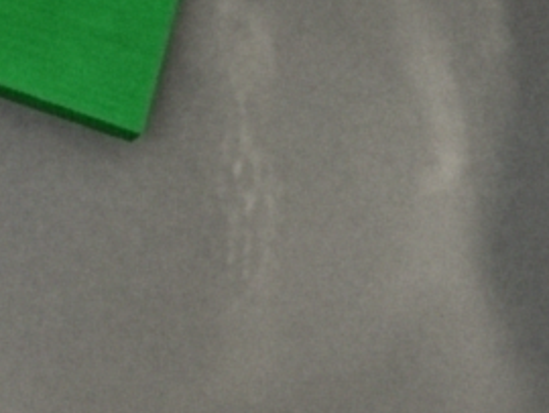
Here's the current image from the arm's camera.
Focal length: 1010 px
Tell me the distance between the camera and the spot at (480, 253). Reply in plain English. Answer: From the lens, the spot at (480, 253) is about 26.1 cm away.
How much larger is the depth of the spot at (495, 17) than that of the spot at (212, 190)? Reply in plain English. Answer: Measured from the camera, the spot at (495, 17) sits behind the spot at (212, 190) by 4.4 cm.
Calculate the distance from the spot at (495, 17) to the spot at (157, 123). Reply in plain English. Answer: The spot at (495, 17) and the spot at (157, 123) sit about 10.3 cm from each other.
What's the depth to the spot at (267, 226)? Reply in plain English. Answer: The distance between the lens and the spot at (267, 226) is 23.7 cm.
